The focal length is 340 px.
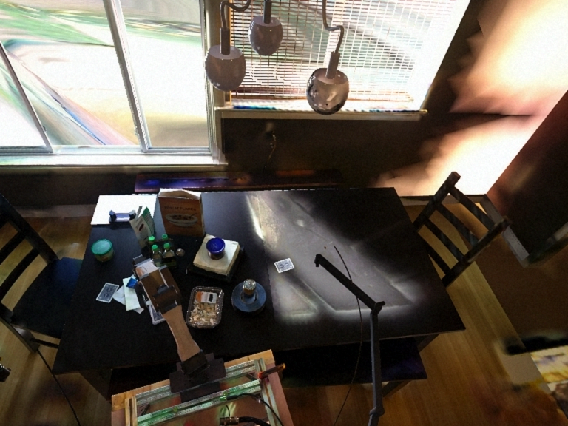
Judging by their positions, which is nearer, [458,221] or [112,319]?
[112,319]

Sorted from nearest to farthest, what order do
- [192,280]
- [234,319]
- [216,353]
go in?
[216,353] → [234,319] → [192,280]

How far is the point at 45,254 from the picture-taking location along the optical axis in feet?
6.101

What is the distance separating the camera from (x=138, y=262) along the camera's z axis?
1361 mm

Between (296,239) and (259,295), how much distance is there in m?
0.418

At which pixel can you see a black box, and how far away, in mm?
[221, 280], 1614 mm

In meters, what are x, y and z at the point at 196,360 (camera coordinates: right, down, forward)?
(-0.300, 0.505, 1.175)

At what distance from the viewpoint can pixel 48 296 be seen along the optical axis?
5.866ft

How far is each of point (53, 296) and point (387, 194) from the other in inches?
78.39

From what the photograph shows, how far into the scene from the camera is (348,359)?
1.755 m

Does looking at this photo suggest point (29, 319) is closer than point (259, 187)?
Yes

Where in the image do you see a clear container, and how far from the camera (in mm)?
(211, 298), 1507 mm

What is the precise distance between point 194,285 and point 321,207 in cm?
86.3

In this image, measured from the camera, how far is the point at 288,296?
162.9 cm

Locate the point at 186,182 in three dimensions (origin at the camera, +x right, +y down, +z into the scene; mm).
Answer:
(-699, -221, 2467)

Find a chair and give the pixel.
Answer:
(33, 305)

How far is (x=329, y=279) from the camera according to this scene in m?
1.718

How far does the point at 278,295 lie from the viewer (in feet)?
5.343

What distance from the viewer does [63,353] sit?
1353 millimetres

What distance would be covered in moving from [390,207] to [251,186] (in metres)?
0.991

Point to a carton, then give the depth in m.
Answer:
(179, 203), 1.609 m
